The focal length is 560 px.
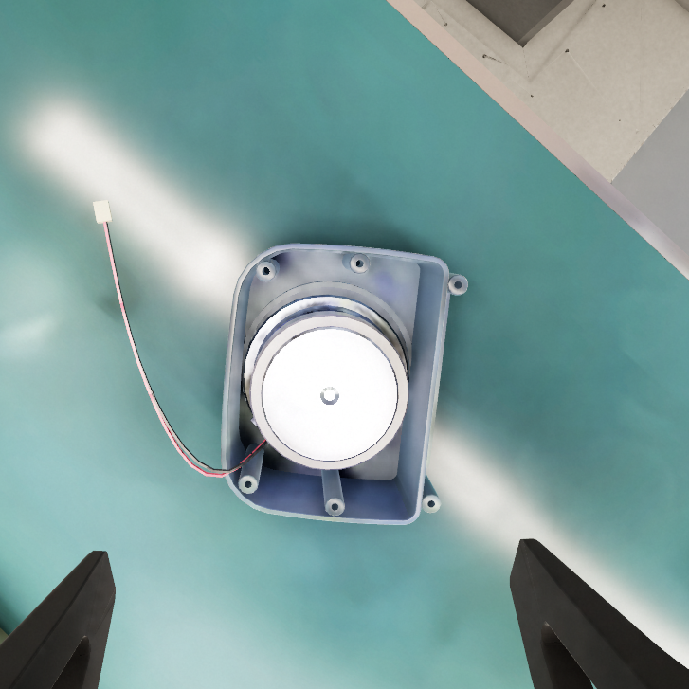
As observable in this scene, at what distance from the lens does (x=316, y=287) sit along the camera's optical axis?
0.576 ft

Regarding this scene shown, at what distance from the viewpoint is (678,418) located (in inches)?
8.18

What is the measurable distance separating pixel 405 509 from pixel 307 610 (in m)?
0.069

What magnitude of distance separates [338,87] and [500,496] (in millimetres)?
152

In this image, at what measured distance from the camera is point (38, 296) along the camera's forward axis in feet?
0.596

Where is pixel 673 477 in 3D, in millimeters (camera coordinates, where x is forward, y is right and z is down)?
(211, 115, 46)

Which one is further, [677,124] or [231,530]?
[677,124]

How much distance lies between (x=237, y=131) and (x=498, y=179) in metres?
0.088

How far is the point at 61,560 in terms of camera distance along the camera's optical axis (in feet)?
0.653

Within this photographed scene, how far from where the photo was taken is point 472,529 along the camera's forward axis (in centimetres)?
20.9

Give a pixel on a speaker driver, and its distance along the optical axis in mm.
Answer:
(325,389), 156 mm

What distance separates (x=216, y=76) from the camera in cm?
17.4

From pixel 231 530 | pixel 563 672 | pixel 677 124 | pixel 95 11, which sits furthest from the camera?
pixel 677 124

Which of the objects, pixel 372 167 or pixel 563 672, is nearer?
pixel 563 672

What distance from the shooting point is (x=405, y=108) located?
18.1cm

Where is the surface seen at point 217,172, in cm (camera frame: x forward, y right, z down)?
(18.0, -4.3, -5.7)

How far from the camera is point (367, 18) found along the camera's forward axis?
0.175 metres

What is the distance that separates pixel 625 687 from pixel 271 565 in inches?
5.54
